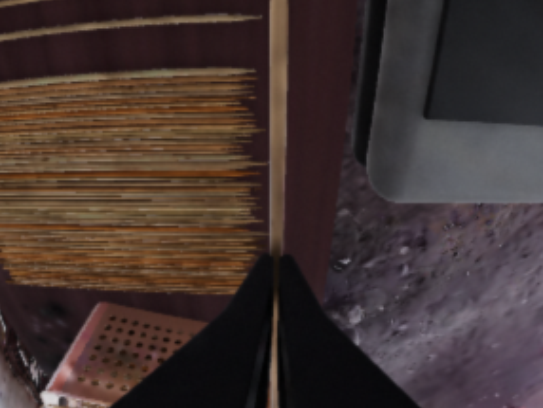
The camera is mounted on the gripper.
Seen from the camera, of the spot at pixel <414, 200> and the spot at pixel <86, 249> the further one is the spot at pixel <414, 200>.
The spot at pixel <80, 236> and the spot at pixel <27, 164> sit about 7.3 cm from each other.
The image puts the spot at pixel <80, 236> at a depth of 34.3 cm.
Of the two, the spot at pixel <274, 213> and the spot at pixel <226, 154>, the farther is the spot at pixel <226, 154>.
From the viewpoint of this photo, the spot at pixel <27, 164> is 29.8 cm away.
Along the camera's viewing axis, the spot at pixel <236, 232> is 33.9 cm out.
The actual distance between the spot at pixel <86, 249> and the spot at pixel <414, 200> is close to 36.8 cm.
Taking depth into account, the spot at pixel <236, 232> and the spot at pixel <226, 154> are 6.9 cm apart.
